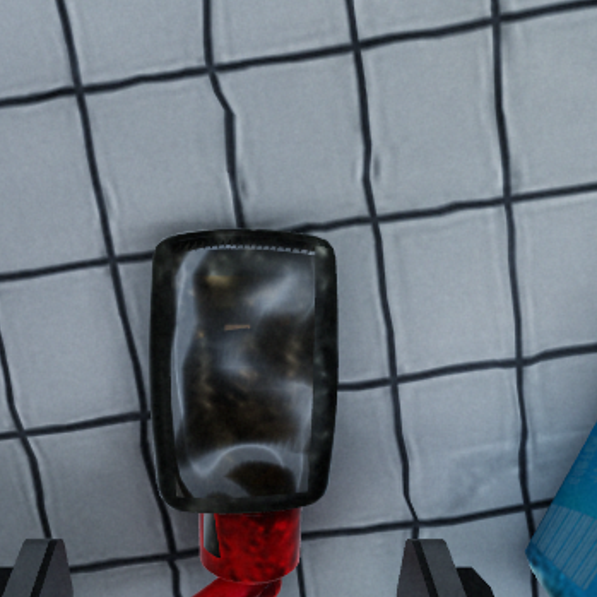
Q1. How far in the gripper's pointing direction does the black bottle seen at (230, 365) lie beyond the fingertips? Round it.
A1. around 5 cm

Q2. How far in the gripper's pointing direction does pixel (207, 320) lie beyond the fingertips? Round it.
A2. around 5 cm

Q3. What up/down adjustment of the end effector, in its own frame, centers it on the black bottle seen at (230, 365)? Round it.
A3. up: 2 cm

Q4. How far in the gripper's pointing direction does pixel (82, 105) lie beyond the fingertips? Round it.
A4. around 10 cm

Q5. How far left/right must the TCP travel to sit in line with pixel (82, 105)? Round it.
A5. left: 4 cm

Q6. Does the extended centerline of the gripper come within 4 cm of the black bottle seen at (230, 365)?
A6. yep

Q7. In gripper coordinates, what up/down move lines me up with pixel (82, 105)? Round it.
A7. up: 7 cm

